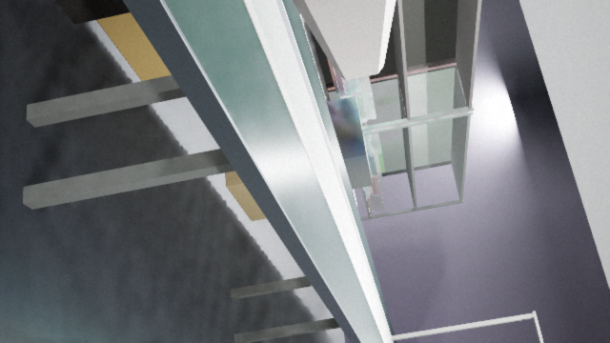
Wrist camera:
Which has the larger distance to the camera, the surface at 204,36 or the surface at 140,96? The surface at 140,96.
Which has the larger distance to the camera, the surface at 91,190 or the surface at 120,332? The surface at 120,332.
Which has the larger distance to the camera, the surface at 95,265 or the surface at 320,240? The surface at 95,265.
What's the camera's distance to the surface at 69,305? 167 centimeters.
